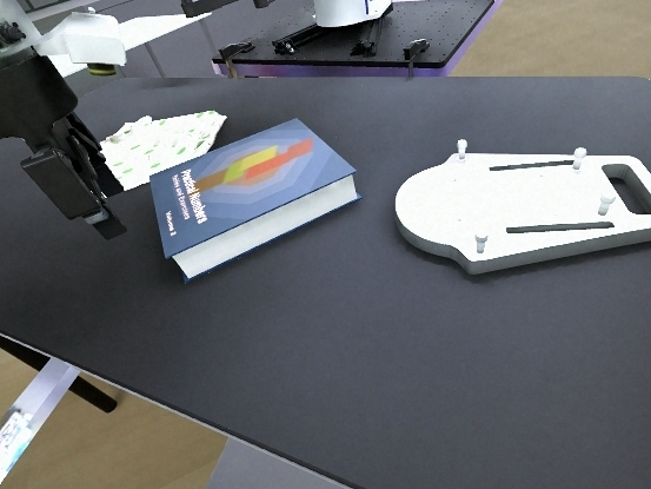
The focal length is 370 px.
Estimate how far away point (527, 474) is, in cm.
24.4
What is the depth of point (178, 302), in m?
0.401
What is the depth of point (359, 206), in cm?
47.2
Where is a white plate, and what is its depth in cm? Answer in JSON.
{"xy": [546, 222], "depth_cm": 37.4}
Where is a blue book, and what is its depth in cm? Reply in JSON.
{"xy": [232, 202], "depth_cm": 44.5}
